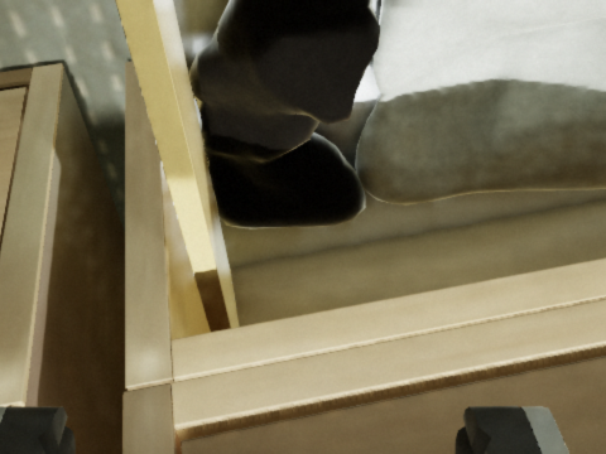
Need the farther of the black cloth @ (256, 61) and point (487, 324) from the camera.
the black cloth @ (256, 61)
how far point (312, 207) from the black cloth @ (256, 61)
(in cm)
approximately 14.5cm
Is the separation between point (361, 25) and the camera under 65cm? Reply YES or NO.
YES
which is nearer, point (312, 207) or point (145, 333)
point (145, 333)
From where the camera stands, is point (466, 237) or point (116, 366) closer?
point (116, 366)
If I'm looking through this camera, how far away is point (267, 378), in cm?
approximately 24.5cm
